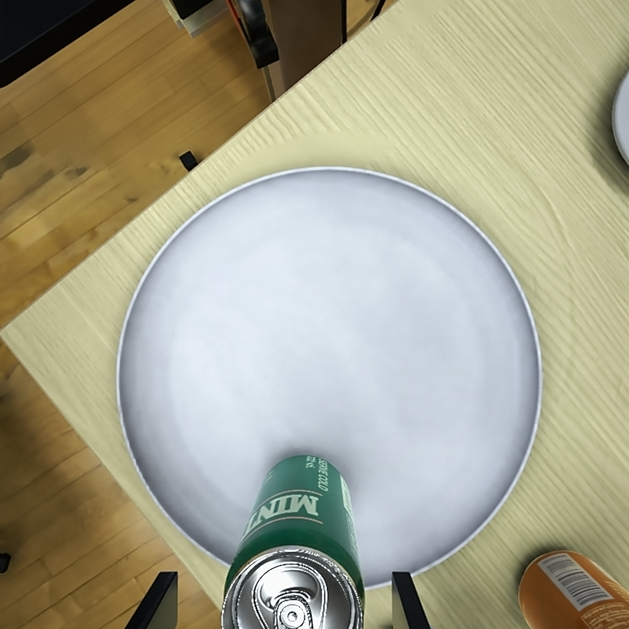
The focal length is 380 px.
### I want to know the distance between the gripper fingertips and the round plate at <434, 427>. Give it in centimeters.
12.9 cm

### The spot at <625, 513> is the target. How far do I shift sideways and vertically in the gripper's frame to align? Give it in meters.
0.215 m right, then 0.017 m down

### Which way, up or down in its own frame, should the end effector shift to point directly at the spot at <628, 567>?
down

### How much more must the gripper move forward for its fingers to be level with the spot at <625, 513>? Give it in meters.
0.085 m

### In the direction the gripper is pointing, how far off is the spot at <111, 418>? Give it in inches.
3.6 in

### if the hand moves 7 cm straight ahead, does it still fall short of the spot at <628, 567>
yes

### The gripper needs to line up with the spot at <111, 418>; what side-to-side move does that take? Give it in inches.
4.9 in left

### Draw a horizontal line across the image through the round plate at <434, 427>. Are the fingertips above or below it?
below

